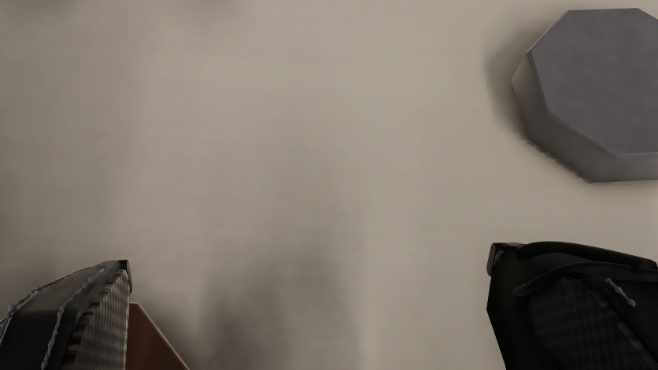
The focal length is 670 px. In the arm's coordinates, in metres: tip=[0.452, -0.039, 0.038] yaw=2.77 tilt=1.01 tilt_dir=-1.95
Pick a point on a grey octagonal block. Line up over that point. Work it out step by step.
Grey octagonal block: pixel (638, 110)
Spot straight below the gripper: (295, 338)
Offset right in the image ≈ 0.082 m
Offset up in the image ≈ 0.047 m
Image right, in the arm's axes = (cos(yaw), sin(yaw)) = (cos(2.77), sin(2.77)) = (-0.932, 0.363)
Image up, in the arm's axes = (-sin(yaw), cos(yaw)) = (-0.363, -0.932)
Move = offset right · image right + offset up · image up = 0.082 · (-0.932, 0.363) + 0.047 · (-0.363, -0.932) = (-0.093, -0.014) m
Goal = tip + move = (0.452, -0.039) + (-0.093, -0.014) = (0.359, -0.053) m
Distance to move = √((-0.093)² + (-0.014)²) = 0.094 m
Lined up before the move (within 0.02 m)? 0.094 ≥ 0.02, so no
